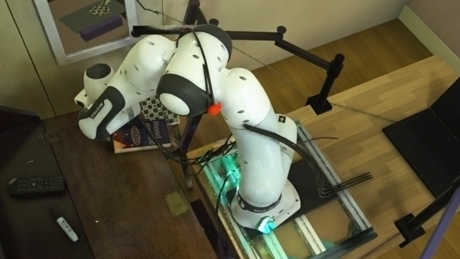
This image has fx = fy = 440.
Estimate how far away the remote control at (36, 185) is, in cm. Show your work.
Actual size: about 16.3 cm
Opposite edges: (8, 188), (64, 183)
Size in the image = sqrt((64 - 8)^2 + (188 - 183)^2) = 56 px
Distance = focal length * actual size / size in the image = 440 * 16.3 / 56 = 128.1 cm
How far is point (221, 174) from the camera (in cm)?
152.6
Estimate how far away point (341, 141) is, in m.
1.647
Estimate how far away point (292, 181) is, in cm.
147.6
